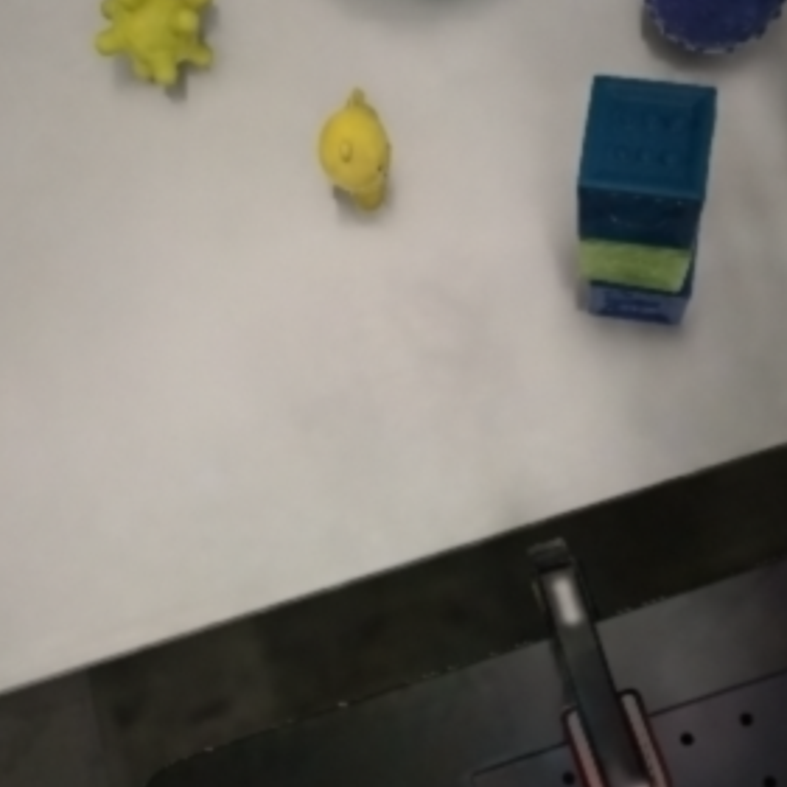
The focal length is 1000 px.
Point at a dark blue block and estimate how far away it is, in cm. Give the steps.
Pixel: (642, 161)
Opposite edges: (634, 243), (656, 81)
Apparent span = √((656 - 634)² + (243 - 81)²) = 163 px
Actual span ≈ 7.4 cm
Distance from the camera = focal length × actual span / apparent span = 1000 × 7.4 / 163 = 45.4 cm
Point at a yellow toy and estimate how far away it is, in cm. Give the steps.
Pixel: (345, 158)
Opposite edges: (328, 118), (386, 171)
Apparent span = √((386 - 328)² + (171 - 118)²) = 79 px
Actual span ≈ 4.2 cm
Distance from the camera = focal length × actual span / apparent span = 1000 × 4.2 / 79 = 53.2 cm
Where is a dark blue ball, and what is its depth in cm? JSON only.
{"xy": [732, 7], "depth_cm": 54.9}
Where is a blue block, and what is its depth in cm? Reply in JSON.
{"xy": [606, 298], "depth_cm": 55.3}
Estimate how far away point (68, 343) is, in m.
0.606
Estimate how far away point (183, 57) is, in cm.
62.0
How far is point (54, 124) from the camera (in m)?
0.643
